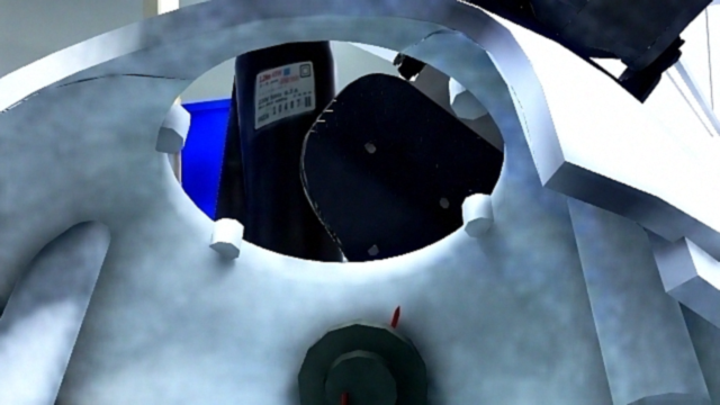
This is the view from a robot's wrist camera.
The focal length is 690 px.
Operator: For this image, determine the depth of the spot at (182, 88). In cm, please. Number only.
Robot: 6.9
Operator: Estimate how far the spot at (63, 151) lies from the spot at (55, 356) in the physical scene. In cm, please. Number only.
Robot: 2.0
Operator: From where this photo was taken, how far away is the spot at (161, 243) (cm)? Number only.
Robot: 8.4
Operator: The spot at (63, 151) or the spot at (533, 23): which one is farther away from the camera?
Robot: spot at (533, 23)
